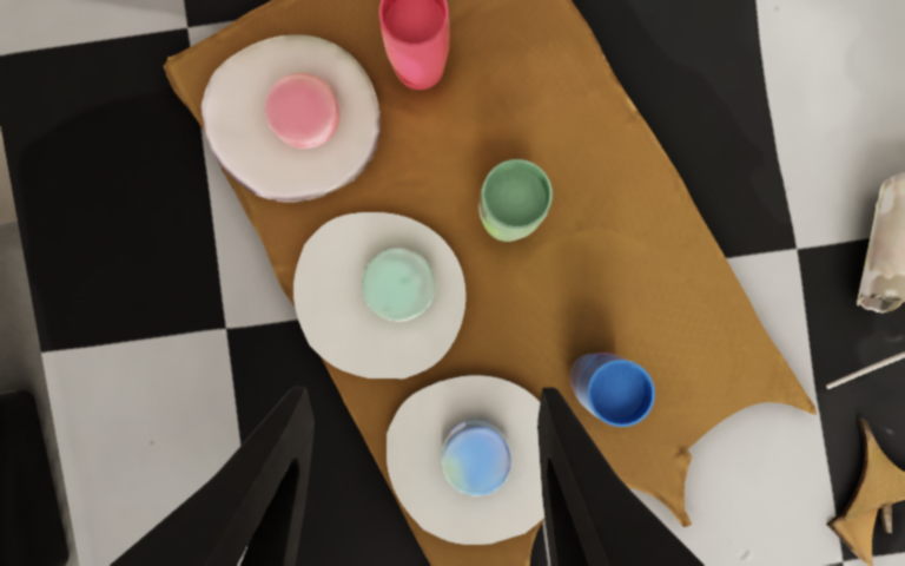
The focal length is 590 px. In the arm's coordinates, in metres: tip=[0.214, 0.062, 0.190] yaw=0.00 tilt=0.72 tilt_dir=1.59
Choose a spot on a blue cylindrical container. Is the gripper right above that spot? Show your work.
Blue cylindrical container: pixel (618, 399)
Going straight down, the gripper lands at: (442, 356)
Offset right in the picture ≈ 0.065 m
Offset up in the picture ≈ -0.012 m
Picture right, in the arm's axes = (cos(yaw), sin(yaw)) = (cos(0.00), sin(0.00)) = (1.000, 0.000)
Picture up, in the arm's axes = (-sin(yaw), cos(yaw)) = (0.000, 1.000)
Move = offset right × picture right + offset up × picture up = 0.065 × (1.000, 0.000) + (-0.012) × (0.000, 1.000) = (0.065, -0.012) m
Target = tip + move = (0.214, 0.062) + (0.065, -0.012) = (0.279, 0.050) m
Distance to move = √(0.065² + (-0.012)²) = 0.066 m
Lined up (within 0.02 m)? 0.066 ≥ 0.02, so no
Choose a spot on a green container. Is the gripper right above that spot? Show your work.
Green container: pixel (522, 191)
Going straight down, the gripper lands at: (442, 356)
Offset right in the picture ≈ 0.031 m
Offset up in the picture ≈ 0.064 m
Picture right, in the arm's axes = (cos(yaw), sin(yaw)) = (cos(0.00), sin(0.00)) = (1.000, 0.000)
Picture up, in the arm's axes = (-sin(yaw), cos(yaw)) = (0.000, 1.000)
Move = offset right × picture right + offset up × picture up = 0.031 × (1.000, 0.000) + 0.064 × (0.000, 1.000) = (0.031, 0.064) m
Target = tip + move = (0.214, 0.062) + (0.031, 0.064) = (0.245, 0.126) m
Distance to move = √(0.031² + 0.064²) = 0.071 m
Lined up (within 0.02 m)? 0.071 ≥ 0.02, so no
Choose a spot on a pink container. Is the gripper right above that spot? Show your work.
Pink container: pixel (429, 28)
Going straight down, the gripper lands at: (442, 356)
Offset right in the picture ≈ -0.004 m
Offset up in the picture ≈ 0.126 m
Picture right, in the arm's axes = (cos(yaw), sin(yaw)) = (cos(0.00), sin(0.00)) = (1.000, 0.000)
Picture up, in the arm's axes = (-sin(yaw), cos(yaw)) = (0.000, 1.000)
Move = offset right × picture right + offset up × picture up = -0.004 × (1.000, 0.000) + 0.126 × (0.000, 1.000) = (-0.004, 0.126) m
Target = tip + move = (0.214, 0.062) + (-0.004, 0.126) = (0.210, 0.188) m
Distance to move = √((-0.004)² + 0.126²) = 0.126 m
Lined up (within 0.02 m)? 0.126 ≥ 0.02, so no
